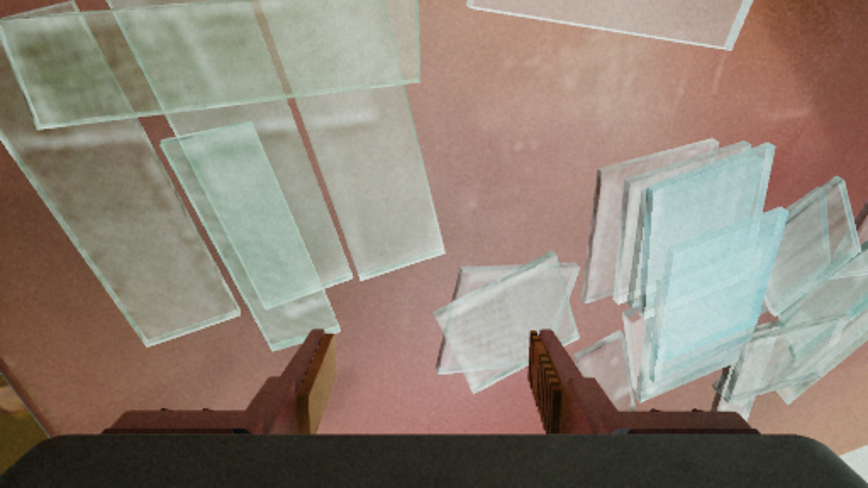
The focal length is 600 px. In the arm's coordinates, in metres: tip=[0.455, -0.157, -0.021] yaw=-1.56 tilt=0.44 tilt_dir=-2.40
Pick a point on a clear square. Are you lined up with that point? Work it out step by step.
Clear square: at (490, 329)
Going straight down, the gripper lands at: (397, 277)
Offset right in the image: about 0.034 m
Offset up in the image: about -0.026 m
Image right, in the arm's axes = (cos(yaw), sin(yaw)) = (cos(-1.56), sin(-1.56)) = (0.011, -1.000)
Image up, in the arm's axes = (-sin(yaw), cos(yaw)) = (1.000, 0.011)
Move = offset right * image right + offset up * image up = 0.034 * (0.011, -1.000) + (-0.026) * (1.000, 0.011) = (-0.026, -0.034) m
Goal = tip + move = (0.455, -0.157) + (-0.026, -0.034) = (0.429, -0.191) m
Distance to move = sqrt((-0.026)^2 + (-0.034)^2) = 0.043 m
Lined up (within 0.02 m)? 0.043 >= 0.02, so no
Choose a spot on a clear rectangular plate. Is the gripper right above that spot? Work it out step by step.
Clear rectangular plate: at (604, 216)
Going straight down, the gripper lands at: (397, 277)
Offset right in the image: about 0.078 m
Offset up in the image: about 0.014 m
Image right, in the arm's axes = (cos(yaw), sin(yaw)) = (cos(-1.56), sin(-1.56)) = (0.011, -1.000)
Image up, in the arm's axes = (-sin(yaw), cos(yaw)) = (1.000, 0.011)
Move = offset right * image right + offset up * image up = 0.078 * (0.011, -1.000) + 0.014 * (1.000, 0.011) = (0.015, -0.078) m
Goal = tip + move = (0.455, -0.157) + (0.015, -0.078) = (0.470, -0.235) m
Distance to move = sqrt(0.015^2 + (-0.078)^2) = 0.079 m
Lined up (within 0.02 m)? 0.079 >= 0.02, so no
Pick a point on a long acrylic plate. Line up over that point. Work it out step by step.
Long acrylic plate: at (278, 288)
Going straight down, the gripper lands at: (397, 277)
Offset right in the image: about -0.041 m
Offset up in the image: about 0.011 m
Image right, in the arm's axes = (cos(yaw), sin(yaw)) = (cos(-1.56), sin(-1.56)) = (0.011, -1.000)
Image up, in the arm's axes = (-sin(yaw), cos(yaw)) = (1.000, 0.011)
Move = offset right * image right + offset up * image up = -0.041 * (0.011, -1.000) + 0.011 * (1.000, 0.011) = (0.011, 0.041) m
Goal = tip + move = (0.455, -0.157) + (0.011, 0.041) = (0.466, -0.116) m
Distance to move = sqrt(0.011^2 + 0.041^2) = 0.042 m
Lined up to begin with (within 0.02 m)? 0.042 >= 0.02, so no
